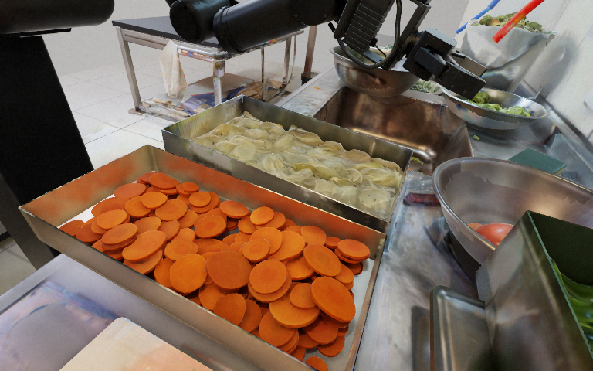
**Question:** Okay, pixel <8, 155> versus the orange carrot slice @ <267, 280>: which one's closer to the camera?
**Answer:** The orange carrot slice @ <267, 280>.

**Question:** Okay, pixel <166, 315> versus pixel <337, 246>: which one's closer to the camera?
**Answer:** Pixel <166, 315>.

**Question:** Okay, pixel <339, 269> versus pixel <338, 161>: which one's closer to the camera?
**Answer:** Pixel <339, 269>.

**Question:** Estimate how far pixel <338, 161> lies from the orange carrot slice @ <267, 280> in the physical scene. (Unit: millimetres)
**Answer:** 285 millimeters.

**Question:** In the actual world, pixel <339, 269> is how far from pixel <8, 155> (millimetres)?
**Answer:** 596 millimeters.

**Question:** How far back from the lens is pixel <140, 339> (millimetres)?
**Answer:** 238 millimeters.

